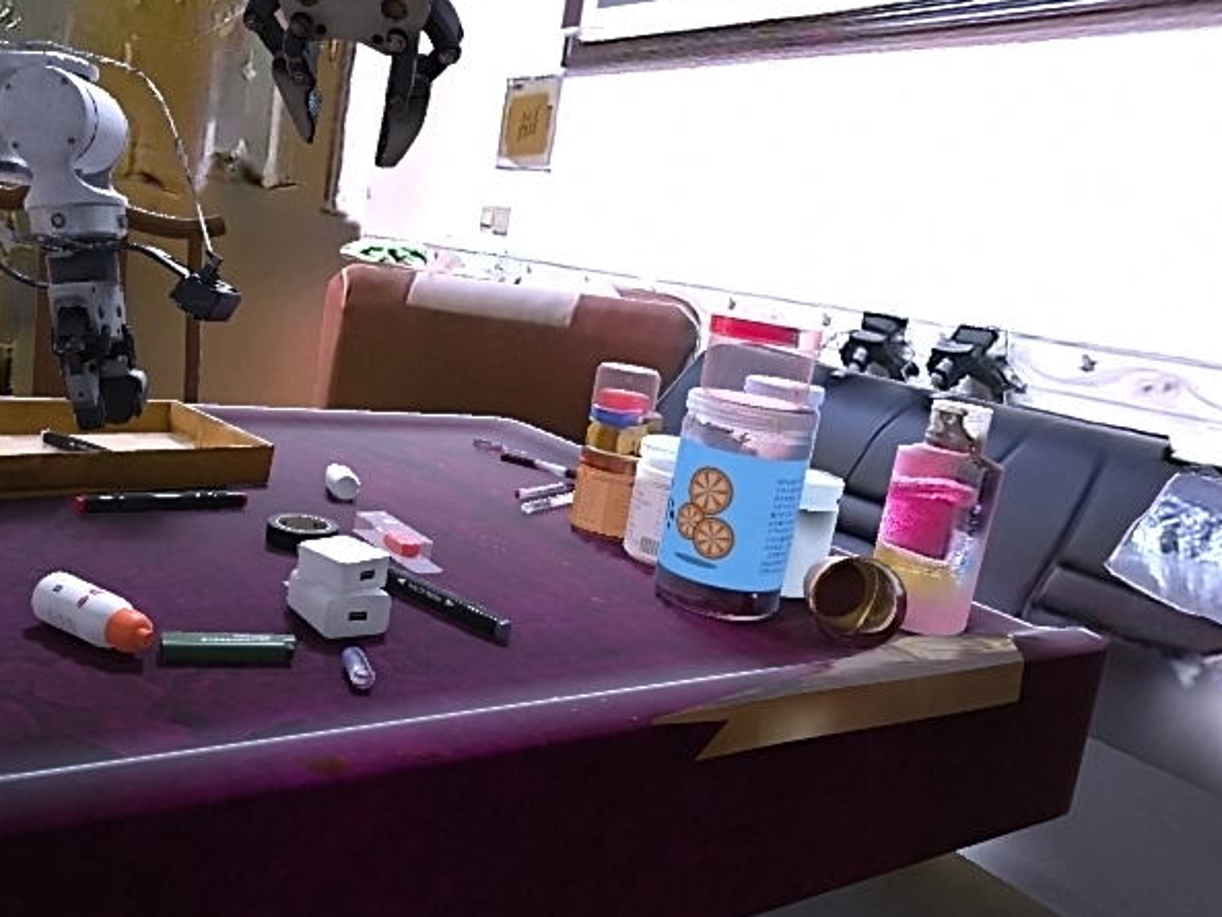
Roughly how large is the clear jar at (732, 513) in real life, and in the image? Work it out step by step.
Actual size: about 15.4 cm
Edges: (713, 615), (749, 424)
Apparent size = sqrt((749 - 713)^2 + (615 - 424)^2) = 194 px
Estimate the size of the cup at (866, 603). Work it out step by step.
Actual size: about 7.5 cm
Edges: (808, 603), (906, 603)
Apparent size = 906 - 808 = 98 px
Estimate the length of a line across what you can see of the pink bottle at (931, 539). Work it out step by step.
Actual size: about 15.1 cm
Edges: (908, 630), (953, 453)
Apparent size = sqrt((953 - 908)^2 + (630 - 453)^2) = 183 px
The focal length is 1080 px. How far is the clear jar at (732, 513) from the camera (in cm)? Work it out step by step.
Distance = focal length * actual size / apparent size = 1080 * 15.4 / 194 = 85.7 cm
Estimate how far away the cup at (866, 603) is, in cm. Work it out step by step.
Distance = focal length * actual size / apparent size = 1080 * 7.5 / 98 = 82.7 cm
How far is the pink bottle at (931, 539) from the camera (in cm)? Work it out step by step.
Distance = focal length * actual size / apparent size = 1080 * 15.1 / 183 = 89.1 cm
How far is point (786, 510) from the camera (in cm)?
85.2
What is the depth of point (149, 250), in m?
0.918
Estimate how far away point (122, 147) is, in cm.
94.0
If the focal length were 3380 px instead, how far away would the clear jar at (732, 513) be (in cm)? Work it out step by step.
Distance = focal length * actual size / apparent size = 3380 * 15.4 / 194 = 268.3 cm
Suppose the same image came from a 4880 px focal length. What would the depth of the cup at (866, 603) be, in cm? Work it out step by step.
Distance = focal length * actual size / apparent size = 4880 * 7.5 / 98 = 373.5 cm
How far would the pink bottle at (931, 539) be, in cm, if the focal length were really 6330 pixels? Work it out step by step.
Distance = focal length * actual size / apparent size = 6330 * 15.1 / 183 = 522.3 cm
